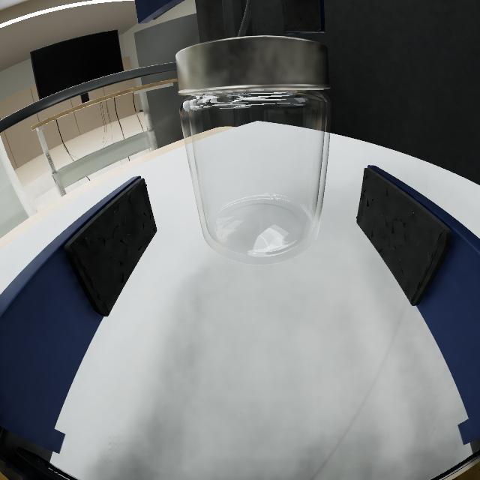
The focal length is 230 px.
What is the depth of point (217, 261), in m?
0.13
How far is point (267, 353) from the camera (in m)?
0.09
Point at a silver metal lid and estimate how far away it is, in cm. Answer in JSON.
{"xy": [260, 56], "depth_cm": 6.2}
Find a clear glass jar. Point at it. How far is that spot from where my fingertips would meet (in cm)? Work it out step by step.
Where the fingertips would meet: pixel (255, 197), depth ≈ 9.1 cm
Clear glass jar: pixel (269, 153), depth ≈ 8.4 cm
Forward = object depth - fingertip depth = 8.4 - 9.1 = -0.7 cm
Right of the fingertips ≈ 0.5 cm
Down from the fingertips ≈ -1.6 cm
Straight-line distance = sqrt(forward^2 + right^2 + down^2) = sqrt((-0.7)^2 + 0.5^2 + (-1.6)^2) = 1.8 cm
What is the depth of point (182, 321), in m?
0.10
